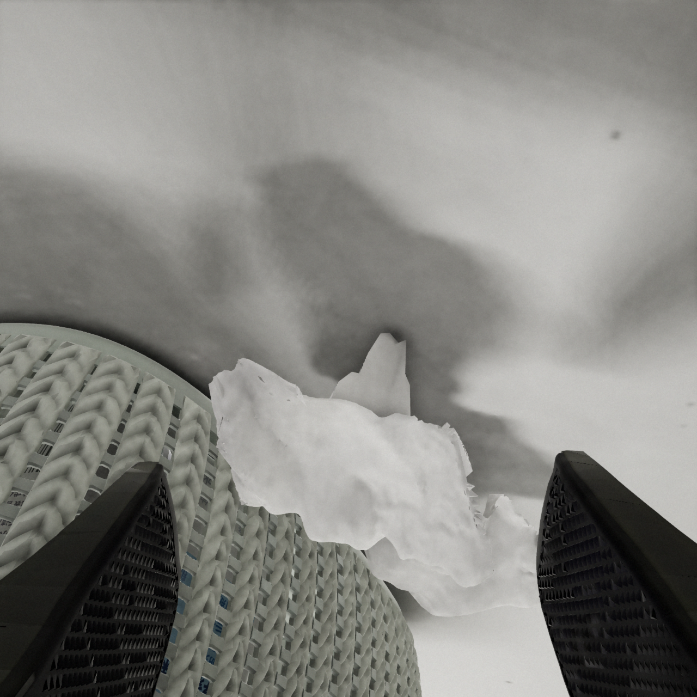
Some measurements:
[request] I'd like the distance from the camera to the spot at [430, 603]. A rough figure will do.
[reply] 16 cm
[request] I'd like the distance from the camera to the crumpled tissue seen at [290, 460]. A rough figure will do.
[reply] 11 cm
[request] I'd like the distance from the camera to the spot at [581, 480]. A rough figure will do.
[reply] 10 cm
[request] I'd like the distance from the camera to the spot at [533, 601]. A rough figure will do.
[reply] 16 cm
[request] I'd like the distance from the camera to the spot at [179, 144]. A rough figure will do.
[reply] 11 cm
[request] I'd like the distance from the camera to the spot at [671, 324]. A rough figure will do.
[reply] 12 cm
